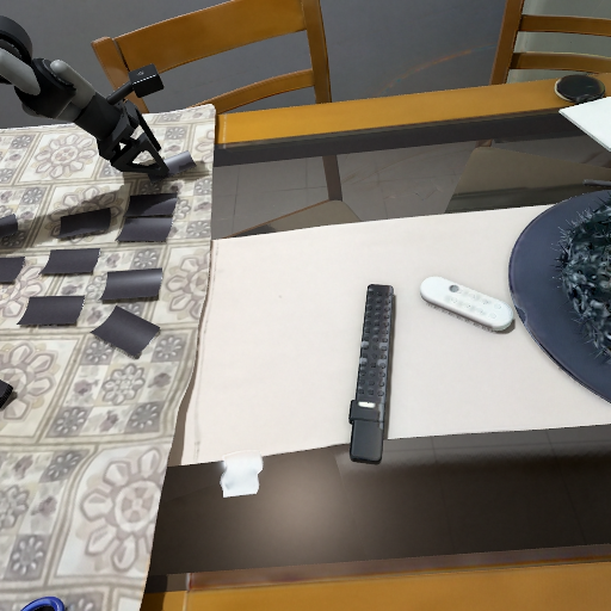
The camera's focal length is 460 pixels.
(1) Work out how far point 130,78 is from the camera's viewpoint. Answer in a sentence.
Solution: The depth is 659 millimetres.
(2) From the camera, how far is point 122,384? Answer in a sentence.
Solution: I'd estimate 555 millimetres.
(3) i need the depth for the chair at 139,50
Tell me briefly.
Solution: Somewhere near 874 millimetres.
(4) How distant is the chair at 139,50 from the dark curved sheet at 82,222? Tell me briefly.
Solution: 378 millimetres or so.
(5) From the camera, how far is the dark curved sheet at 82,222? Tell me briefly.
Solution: 739 millimetres, roughly.
